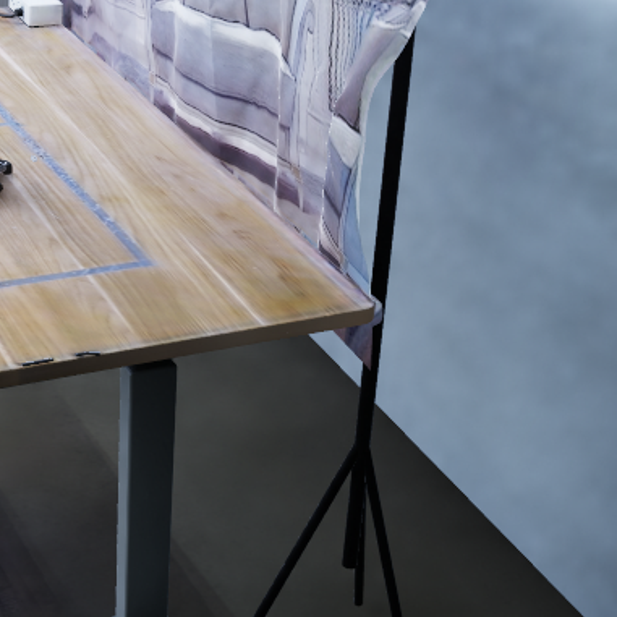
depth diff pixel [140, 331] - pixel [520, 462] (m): -1.07
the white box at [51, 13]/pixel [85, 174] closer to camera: pixel [85, 174]
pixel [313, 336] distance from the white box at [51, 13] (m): 1.13
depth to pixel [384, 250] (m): 2.32
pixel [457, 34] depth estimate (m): 3.13
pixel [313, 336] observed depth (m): 3.88
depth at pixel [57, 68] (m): 2.93
